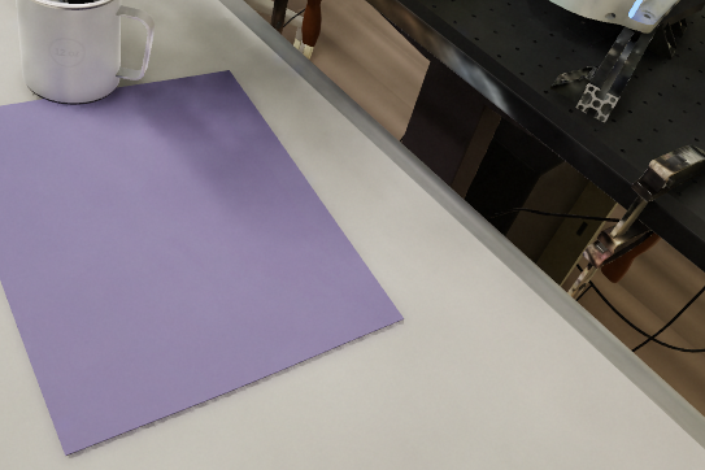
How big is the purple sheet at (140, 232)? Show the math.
Real span ≈ 26.1 cm
Edges: (2, 286), (301, 171)
Span in the image = √((301 − 2)² + (286 − 171)²) = 320 px
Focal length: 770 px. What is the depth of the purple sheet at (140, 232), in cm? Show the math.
Depth = focal length × real span / span in the image = 770 × 26.1 / 320 = 62.8 cm
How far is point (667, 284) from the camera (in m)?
1.796
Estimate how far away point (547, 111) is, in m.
0.713
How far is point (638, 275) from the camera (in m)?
1.792
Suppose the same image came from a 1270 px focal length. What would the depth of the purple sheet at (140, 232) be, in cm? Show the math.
Depth = focal length × real span / span in the image = 1270 × 26.1 / 320 = 103.6 cm
